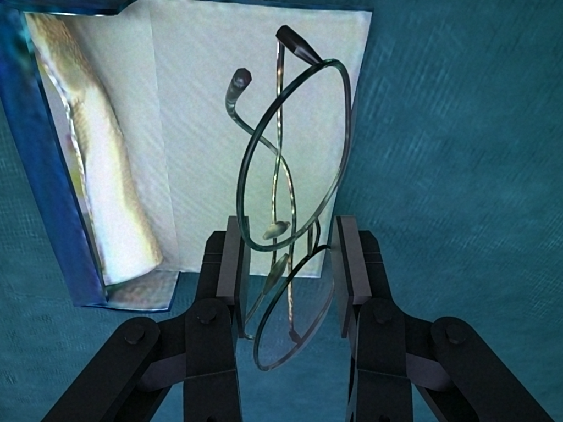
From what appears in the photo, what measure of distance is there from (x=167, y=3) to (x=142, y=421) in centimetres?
14.7

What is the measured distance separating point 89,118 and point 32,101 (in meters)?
0.026

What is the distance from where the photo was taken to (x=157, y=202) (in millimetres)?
229

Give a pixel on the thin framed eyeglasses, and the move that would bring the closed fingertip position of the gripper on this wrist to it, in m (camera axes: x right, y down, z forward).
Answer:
(304,128), offset (0.002, -0.033, -0.043)

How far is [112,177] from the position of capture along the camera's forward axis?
21.0cm

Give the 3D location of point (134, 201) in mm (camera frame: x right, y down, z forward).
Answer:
(-79, -5, 226)

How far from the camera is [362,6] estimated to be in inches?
6.49

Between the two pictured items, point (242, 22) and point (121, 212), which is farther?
point (121, 212)

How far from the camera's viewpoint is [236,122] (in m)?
0.120

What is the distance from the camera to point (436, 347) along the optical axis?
0.354ft

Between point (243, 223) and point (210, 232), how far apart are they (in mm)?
140

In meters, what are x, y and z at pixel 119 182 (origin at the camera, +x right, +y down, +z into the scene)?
(-0.083, -0.015, 0.214)

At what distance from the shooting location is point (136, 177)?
0.218 m

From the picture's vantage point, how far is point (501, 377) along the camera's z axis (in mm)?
101

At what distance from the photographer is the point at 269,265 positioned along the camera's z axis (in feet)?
0.852

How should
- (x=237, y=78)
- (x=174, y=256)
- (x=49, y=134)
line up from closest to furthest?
1. (x=237, y=78)
2. (x=49, y=134)
3. (x=174, y=256)

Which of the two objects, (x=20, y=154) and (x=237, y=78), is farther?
(x=20, y=154)
